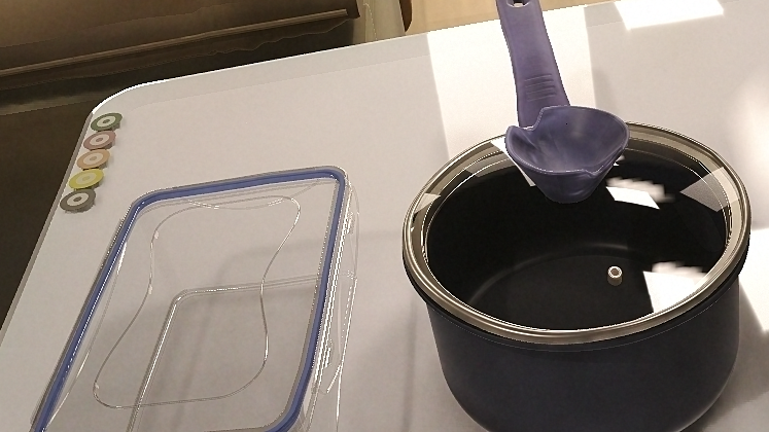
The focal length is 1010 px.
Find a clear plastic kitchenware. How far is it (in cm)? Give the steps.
Pixel: (205, 313)
Edge pixels: (83, 298), (352, 298)
Apparent size = 352 - 83 = 269 px
Real size: about 13.7 cm
Distance from the camera = focal length * real size / apparent size = 1010 * 13.7 / 269 = 51.4 cm
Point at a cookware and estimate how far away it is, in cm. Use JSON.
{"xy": [558, 265], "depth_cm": 44.8}
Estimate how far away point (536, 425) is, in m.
0.47
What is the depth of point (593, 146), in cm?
47.9
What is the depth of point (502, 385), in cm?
46.2
